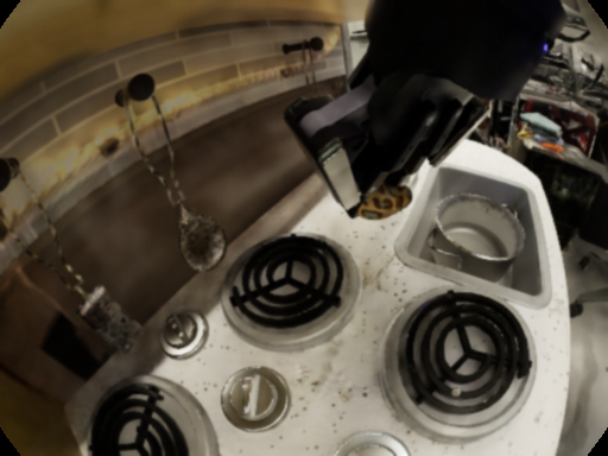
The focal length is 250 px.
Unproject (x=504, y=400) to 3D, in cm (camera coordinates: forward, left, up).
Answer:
(10.6, -14.1, -12.2)

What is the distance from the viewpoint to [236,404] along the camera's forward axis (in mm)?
140

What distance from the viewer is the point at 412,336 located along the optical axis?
0.155 meters

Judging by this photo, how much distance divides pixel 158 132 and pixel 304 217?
19.8cm

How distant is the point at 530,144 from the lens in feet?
2.216

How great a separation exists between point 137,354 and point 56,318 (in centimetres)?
8.7

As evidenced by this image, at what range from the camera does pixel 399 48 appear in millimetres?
62

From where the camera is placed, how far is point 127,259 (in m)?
0.188

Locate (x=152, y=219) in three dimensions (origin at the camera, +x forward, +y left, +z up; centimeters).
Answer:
(20.2, 14.0, 0.8)

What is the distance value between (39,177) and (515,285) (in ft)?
1.541

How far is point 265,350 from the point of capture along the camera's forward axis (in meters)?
0.183

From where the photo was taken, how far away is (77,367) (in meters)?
0.147

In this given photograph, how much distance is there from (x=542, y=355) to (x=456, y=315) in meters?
0.097

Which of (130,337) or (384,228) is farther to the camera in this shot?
(384,228)

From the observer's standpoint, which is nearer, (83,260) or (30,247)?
(30,247)

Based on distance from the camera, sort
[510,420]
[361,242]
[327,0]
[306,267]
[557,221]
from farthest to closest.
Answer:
[557,221] > [361,242] > [306,267] > [327,0] > [510,420]

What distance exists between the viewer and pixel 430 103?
0.086m
